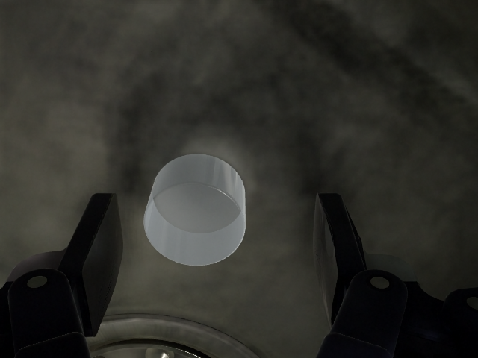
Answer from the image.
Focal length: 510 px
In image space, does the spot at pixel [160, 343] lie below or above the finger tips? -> Below.
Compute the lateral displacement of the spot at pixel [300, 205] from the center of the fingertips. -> Right by 1.0 inches.
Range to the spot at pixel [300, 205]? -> 6.5 inches.
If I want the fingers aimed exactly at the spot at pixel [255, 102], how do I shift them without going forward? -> Right by 0.4 inches / up by 1.3 inches.
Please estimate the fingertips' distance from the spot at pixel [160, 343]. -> 2.8 inches.
